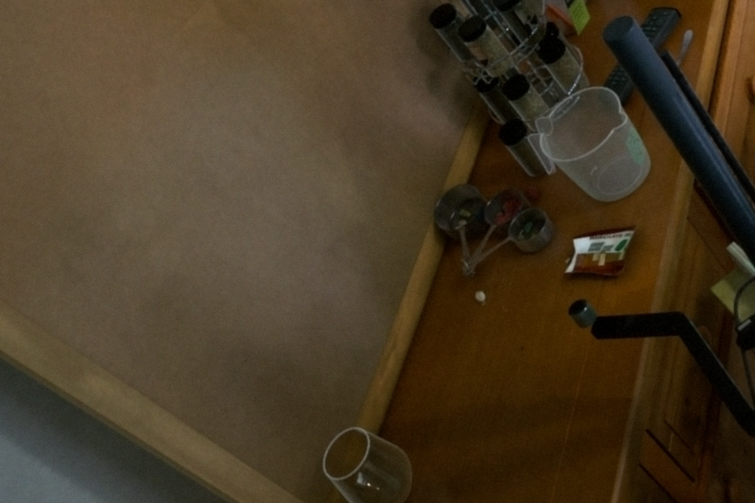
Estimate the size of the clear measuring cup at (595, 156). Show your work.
Real size ≈ 16.2 cm
Edge pixels: (562, 101), (620, 198)
Size in pixels = √((620 - 562)² + (198 - 101)²) = 113 px
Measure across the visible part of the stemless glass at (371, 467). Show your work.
Real size ≈ 8.8 cm
Edge pixels: (343, 495), (394, 445)
Size in pixels = √((394 - 343)² + (495 - 445)²) = 71 px
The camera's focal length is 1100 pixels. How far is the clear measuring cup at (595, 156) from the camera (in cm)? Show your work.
Distance = focal length · real size / size in pixels = 1100 · 16.2 / 113 = 157.7 cm
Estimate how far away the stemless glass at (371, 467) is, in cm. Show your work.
Distance = focal length · real size / size in pixels = 1100 · 8.8 / 71 = 136.3 cm
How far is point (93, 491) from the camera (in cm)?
131.4
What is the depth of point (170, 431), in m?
1.267
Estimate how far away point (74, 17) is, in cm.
127.6
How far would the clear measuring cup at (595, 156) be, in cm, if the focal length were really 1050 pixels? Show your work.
Distance = focal length · real size / size in pixels = 1050 · 16.2 / 113 = 150.5 cm
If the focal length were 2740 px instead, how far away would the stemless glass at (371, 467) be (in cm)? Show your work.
Distance = focal length · real size / size in pixels = 2740 · 8.8 / 71 = 339.6 cm
